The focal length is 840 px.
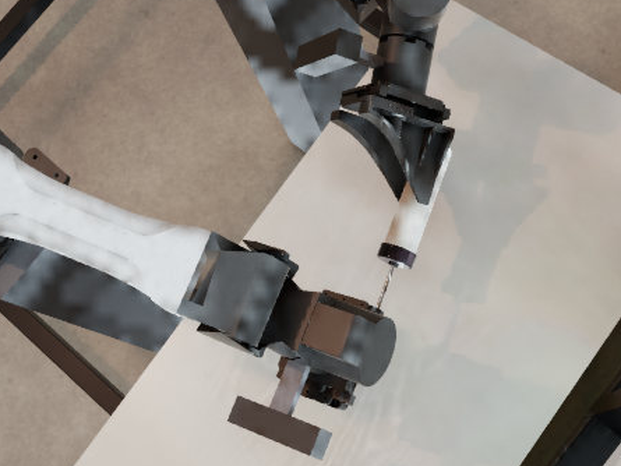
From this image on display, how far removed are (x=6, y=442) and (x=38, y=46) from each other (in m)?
0.910

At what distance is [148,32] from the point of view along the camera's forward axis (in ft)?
6.375

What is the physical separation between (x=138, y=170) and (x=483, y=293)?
111.4 cm

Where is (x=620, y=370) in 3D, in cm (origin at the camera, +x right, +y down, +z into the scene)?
(58.5, 26.0, 156.3)

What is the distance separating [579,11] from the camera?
177.4 centimetres

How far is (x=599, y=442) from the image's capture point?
1413 mm

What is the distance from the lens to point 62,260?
1.081m

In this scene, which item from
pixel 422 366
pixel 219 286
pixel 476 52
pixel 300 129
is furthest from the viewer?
pixel 300 129

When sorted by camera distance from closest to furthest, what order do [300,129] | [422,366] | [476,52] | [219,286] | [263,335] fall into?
[219,286] < [263,335] < [422,366] < [476,52] < [300,129]

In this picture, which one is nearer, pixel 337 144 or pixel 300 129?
pixel 337 144

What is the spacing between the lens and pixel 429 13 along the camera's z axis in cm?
76.4

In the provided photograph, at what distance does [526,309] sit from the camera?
2.985 ft

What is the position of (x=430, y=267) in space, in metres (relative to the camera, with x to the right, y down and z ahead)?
(0.136, 0.039, 0.940)

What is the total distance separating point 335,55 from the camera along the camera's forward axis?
772mm

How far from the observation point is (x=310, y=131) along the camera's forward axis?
1576 mm

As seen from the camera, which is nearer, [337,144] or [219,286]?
[219,286]

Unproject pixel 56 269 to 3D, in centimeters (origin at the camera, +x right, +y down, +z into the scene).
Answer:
(-32.9, 4.8, 108.5)

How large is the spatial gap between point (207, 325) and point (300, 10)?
66.7 centimetres

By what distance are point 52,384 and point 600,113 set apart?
1278mm

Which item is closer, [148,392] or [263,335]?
[263,335]

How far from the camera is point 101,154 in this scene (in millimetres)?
1883

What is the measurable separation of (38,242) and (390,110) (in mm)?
356

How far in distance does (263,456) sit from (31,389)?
101.0cm
